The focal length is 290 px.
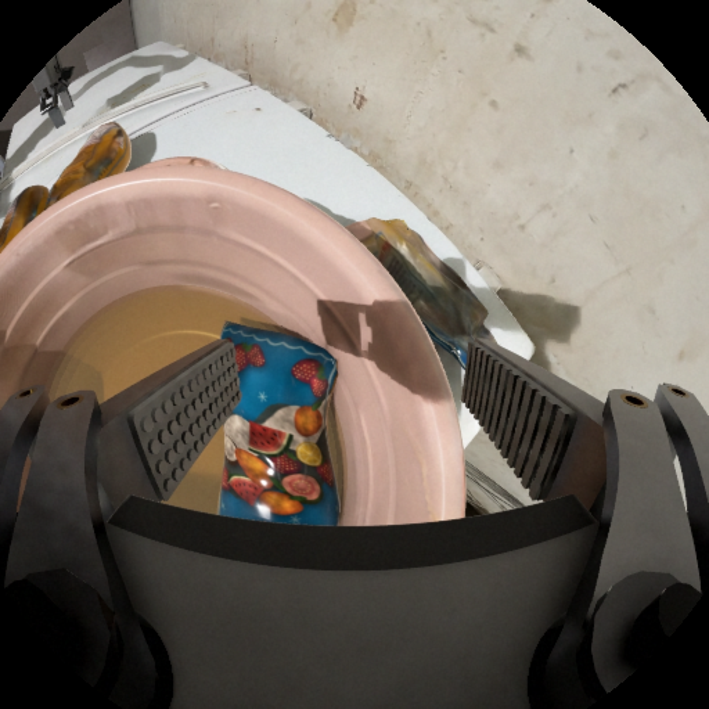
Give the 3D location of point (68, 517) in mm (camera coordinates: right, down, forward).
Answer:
(-25, 14, 14)

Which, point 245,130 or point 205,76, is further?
point 205,76

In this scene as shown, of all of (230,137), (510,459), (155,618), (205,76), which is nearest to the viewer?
(155,618)

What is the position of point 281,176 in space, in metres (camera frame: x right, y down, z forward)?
(-0.105, -0.256, 0.357)

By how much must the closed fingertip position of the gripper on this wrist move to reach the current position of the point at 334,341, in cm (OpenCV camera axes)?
(-1.3, -1.2, 9.6)

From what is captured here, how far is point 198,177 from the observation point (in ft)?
0.471

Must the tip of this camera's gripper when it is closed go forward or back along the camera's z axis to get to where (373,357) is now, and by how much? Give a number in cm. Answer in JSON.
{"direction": "forward", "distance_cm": 6.9}

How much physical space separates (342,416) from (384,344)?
95mm

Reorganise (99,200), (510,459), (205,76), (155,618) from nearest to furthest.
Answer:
(155,618)
(510,459)
(99,200)
(205,76)

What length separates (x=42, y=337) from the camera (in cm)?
15.9

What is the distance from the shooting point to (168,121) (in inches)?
13.58

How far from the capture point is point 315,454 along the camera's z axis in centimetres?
20.5

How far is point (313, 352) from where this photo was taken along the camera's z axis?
213 mm

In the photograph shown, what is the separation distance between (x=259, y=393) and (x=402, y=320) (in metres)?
0.117

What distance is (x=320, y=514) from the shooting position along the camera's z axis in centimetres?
19.8

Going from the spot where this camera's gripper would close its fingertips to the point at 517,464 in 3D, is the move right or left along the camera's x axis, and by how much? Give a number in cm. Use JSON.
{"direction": "right", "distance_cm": 3.9}

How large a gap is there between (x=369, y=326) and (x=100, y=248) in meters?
0.227

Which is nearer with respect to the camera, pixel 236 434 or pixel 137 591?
pixel 137 591

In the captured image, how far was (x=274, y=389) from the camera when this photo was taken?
0.663ft

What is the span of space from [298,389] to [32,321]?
0.854ft

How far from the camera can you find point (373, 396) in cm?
18.5

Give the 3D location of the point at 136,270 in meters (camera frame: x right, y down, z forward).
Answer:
(-0.193, -0.074, 0.201)

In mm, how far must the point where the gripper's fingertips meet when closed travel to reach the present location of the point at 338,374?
113

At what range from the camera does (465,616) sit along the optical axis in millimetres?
14

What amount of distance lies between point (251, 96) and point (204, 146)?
195 mm

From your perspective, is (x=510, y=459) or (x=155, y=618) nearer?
(x=155, y=618)

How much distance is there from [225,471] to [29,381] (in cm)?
22.5
